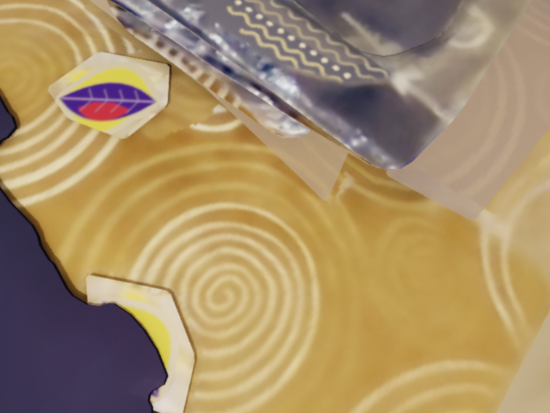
Prompt: Is point (200,379) nearer than 20 inches to the camera or not?
Response: Yes

Prompt: Let me know the depth of the leaf design sticker at pixel (132,100). (Unit: inches)
Response: 15 inches

Prompt: What is the Euclidean distance between point (132,158) and point (200,379)? (Unit: inches)
Response: 5 inches

Prompt: Is point (65,14) or is point (182,22) the farther one from the camera?
Response: Point (65,14)

Prompt: distance the leaf design sticker at pixel (132,100) and point (191,288)
(Unit: inches)
Response: 5 inches

Prompt: Checking: how far is point (403,323) from my camera right now? (Unit: inches)
Response: 13 inches

Prompt: Taking depth into account, what's the distance between point (182,22) and point (65,14)? (Unit: inches)
Response: 4 inches

